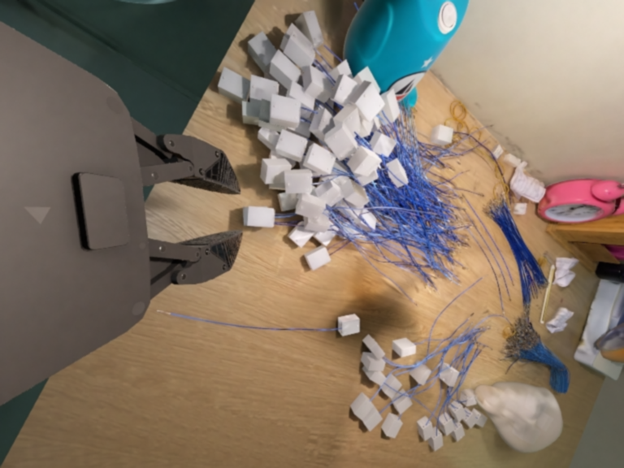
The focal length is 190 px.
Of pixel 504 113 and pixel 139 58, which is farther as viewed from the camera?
pixel 139 58

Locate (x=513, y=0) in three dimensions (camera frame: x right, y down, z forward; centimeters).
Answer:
(23.7, -27.4, 22.8)

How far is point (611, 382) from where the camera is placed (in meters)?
0.895

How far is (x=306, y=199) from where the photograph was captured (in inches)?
9.54

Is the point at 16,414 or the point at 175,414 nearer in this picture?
the point at 175,414

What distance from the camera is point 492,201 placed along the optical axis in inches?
16.22

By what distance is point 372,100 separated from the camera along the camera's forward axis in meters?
0.220

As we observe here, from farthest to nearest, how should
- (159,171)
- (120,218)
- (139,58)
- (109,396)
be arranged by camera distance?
(139,58) > (109,396) > (159,171) > (120,218)

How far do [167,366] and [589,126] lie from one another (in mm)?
730

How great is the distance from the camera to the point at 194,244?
13.1 cm

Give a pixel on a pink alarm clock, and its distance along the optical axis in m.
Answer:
[559,194], 0.406 m

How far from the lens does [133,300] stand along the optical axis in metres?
0.067

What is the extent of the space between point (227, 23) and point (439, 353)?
33.97 inches

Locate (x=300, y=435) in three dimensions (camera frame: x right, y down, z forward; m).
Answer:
(-0.020, 0.349, 0.336)

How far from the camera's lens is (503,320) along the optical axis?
47.2 centimetres

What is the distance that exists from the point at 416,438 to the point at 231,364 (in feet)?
1.472

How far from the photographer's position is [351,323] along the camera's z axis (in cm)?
32.4

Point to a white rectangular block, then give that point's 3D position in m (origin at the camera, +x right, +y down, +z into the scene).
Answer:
[261, 215], at (-0.065, -0.023, 0.248)

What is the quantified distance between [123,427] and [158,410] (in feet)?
0.133
